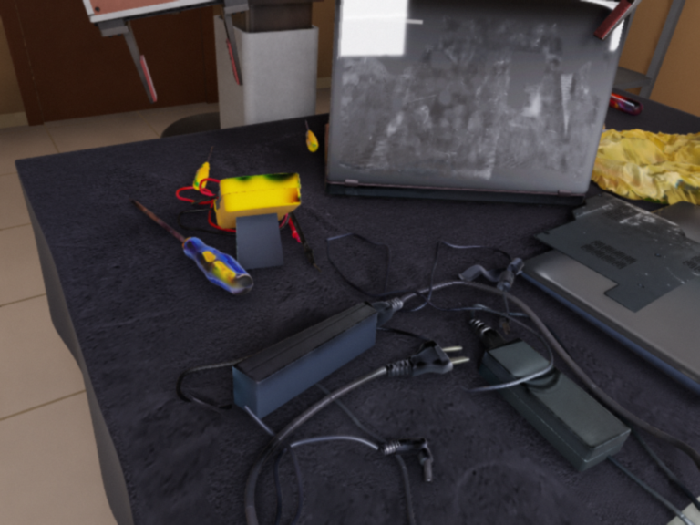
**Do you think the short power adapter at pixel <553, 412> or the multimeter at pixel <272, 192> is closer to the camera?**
short power adapter

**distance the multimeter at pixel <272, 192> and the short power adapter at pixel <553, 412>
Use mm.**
308

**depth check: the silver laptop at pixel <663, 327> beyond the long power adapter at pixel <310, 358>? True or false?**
true

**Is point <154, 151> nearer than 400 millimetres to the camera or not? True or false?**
false

